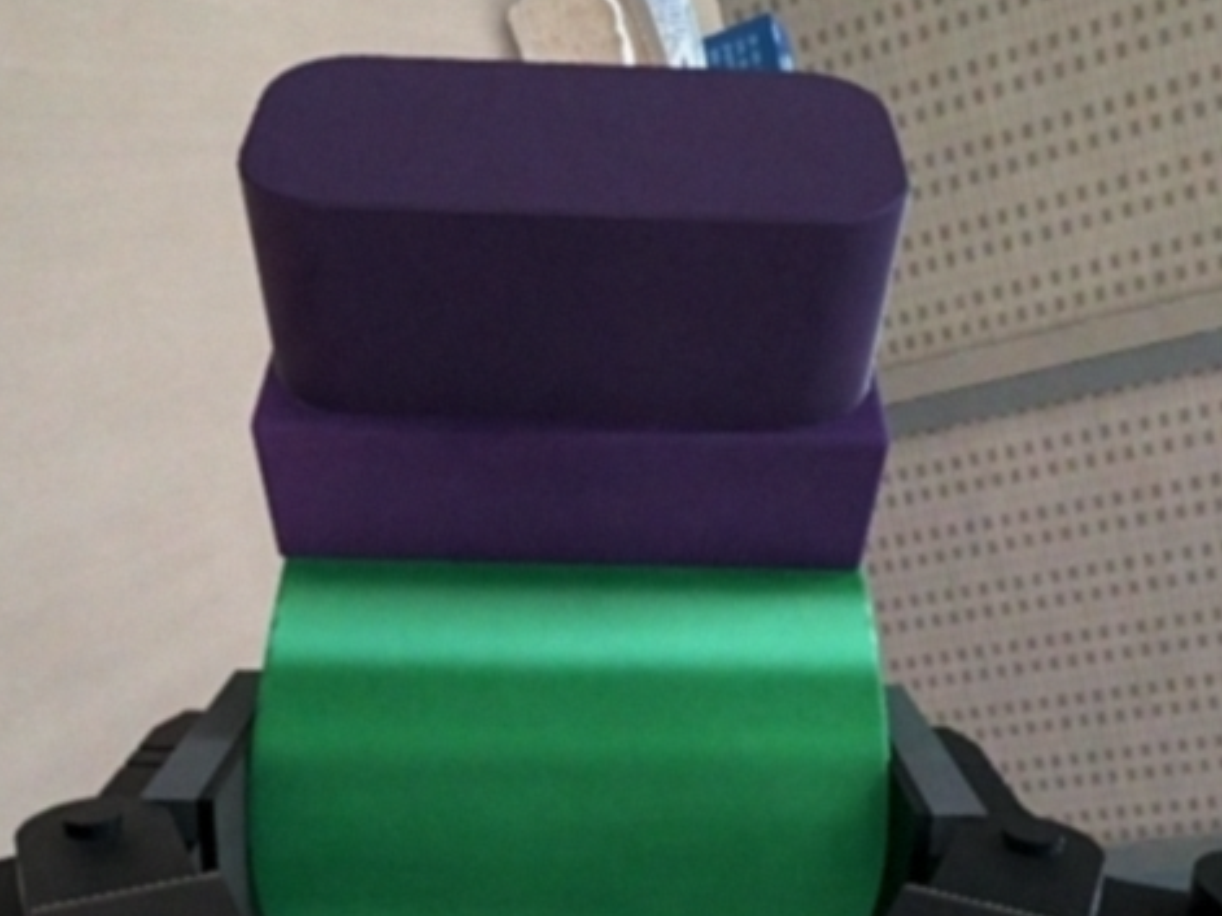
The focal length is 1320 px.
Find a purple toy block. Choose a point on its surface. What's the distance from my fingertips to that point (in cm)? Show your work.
Where the fingertips would meet: pixel (572, 759), depth ≈ 15.4 cm
Purple toy block: pixel (429, 278), depth ≈ 11.6 cm
Forward = object depth - fingertip depth = 11.6 - 15.4 = -3.8 cm
Right of the fingertips ≈ -1.1 cm
Down from the fingertips ≈ -4.6 cm
Distance = sqrt(forward^2 + right^2 + down^2) = sqrt((-3.8)^2 + (-1.1)^2 + (-4.6)^2) = 6.1 cm
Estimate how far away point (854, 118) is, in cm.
12.5
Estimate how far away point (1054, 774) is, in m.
1.335
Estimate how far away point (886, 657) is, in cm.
134.7
